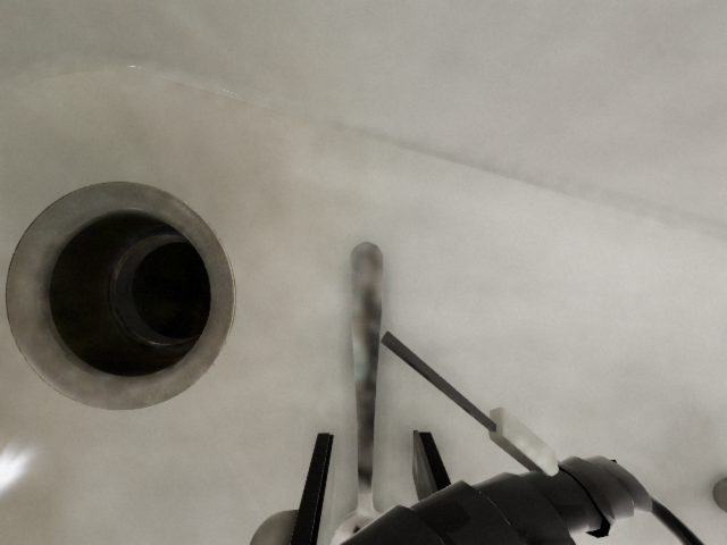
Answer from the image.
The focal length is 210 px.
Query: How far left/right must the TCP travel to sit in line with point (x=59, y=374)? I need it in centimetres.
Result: left 16.2 cm
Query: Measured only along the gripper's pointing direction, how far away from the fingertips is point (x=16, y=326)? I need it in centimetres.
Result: 1.9 cm
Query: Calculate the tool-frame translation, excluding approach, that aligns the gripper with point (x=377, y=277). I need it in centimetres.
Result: right 0.1 cm / up 7.5 cm
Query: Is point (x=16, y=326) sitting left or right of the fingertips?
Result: left
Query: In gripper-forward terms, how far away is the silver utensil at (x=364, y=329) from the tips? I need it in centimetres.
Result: 0.5 cm
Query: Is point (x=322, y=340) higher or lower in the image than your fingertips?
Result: higher
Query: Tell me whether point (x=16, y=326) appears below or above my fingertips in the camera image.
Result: above
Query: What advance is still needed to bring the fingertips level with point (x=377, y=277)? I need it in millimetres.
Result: 9 mm
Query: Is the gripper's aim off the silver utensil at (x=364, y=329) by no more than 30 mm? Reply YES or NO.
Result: NO
